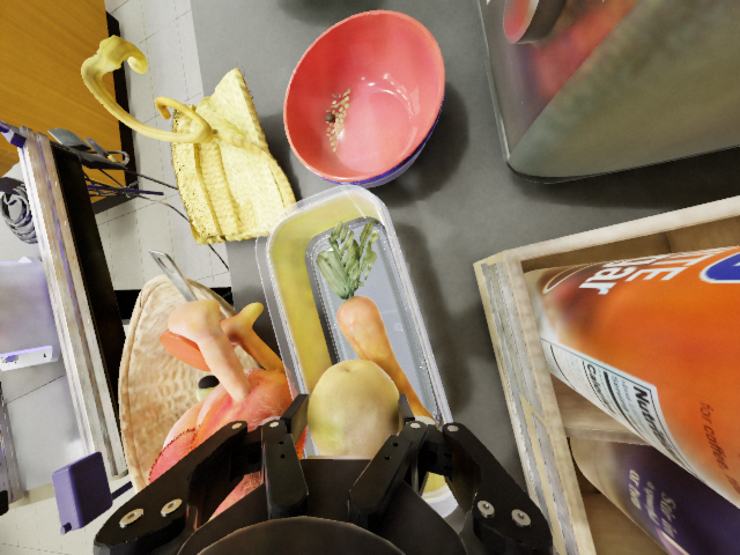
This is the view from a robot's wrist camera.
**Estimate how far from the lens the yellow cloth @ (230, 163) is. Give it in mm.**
Around 253 mm

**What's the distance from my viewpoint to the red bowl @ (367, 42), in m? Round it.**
Around 0.20 m

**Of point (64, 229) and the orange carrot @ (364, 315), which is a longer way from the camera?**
Point (64, 229)

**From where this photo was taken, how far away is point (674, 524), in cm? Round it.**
Around 10 cm

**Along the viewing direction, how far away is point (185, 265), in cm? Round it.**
Around 142 cm

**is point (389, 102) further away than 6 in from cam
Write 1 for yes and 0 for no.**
1

